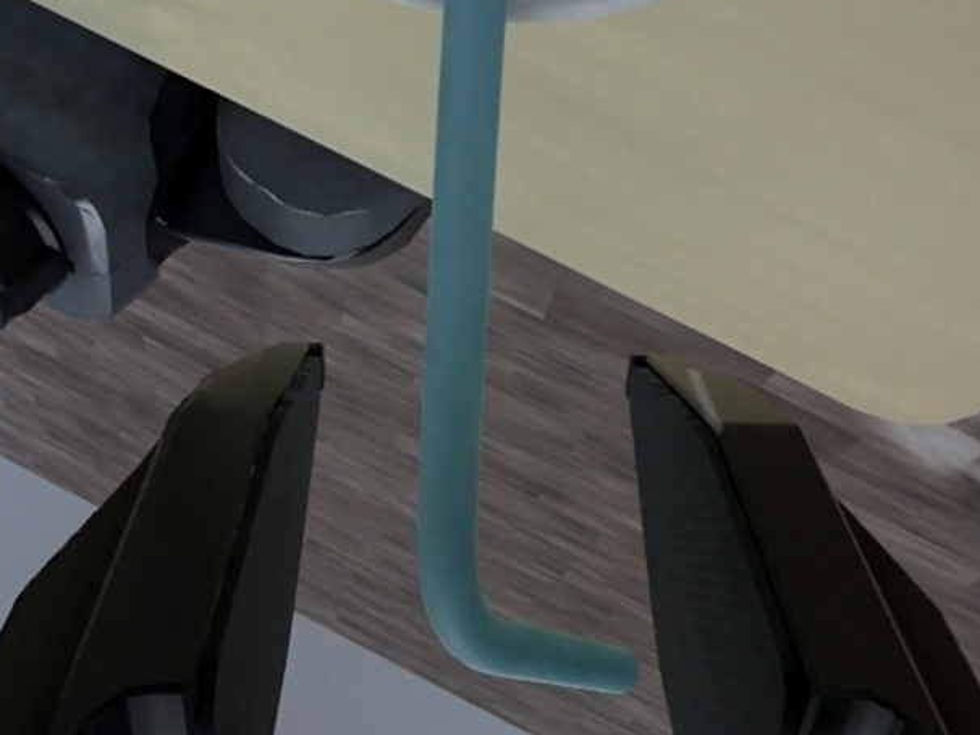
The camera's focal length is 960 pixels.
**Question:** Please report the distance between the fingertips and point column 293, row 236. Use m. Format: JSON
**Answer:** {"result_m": 0.296}

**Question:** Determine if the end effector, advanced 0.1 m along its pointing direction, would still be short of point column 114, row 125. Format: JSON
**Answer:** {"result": true}

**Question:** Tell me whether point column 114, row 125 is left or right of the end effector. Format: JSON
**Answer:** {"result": "left"}

